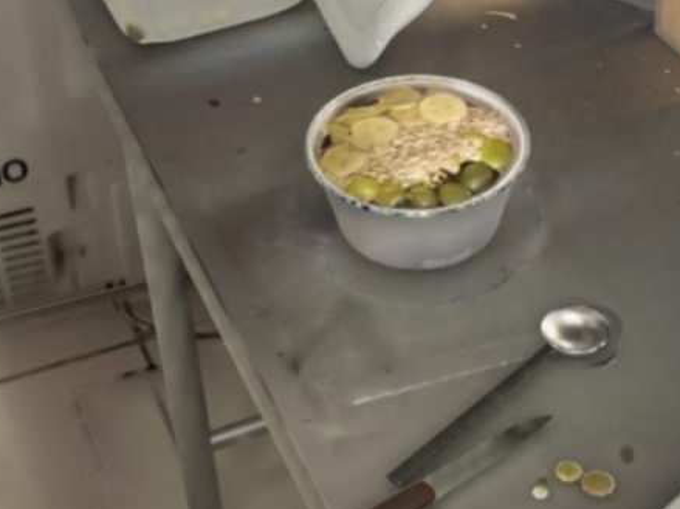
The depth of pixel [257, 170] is 1.039 m.
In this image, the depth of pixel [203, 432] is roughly 1.679 m.
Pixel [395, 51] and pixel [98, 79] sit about 0.220 m from each other.
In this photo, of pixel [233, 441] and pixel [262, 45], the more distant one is pixel [233, 441].
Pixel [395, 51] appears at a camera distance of 1.135 m.
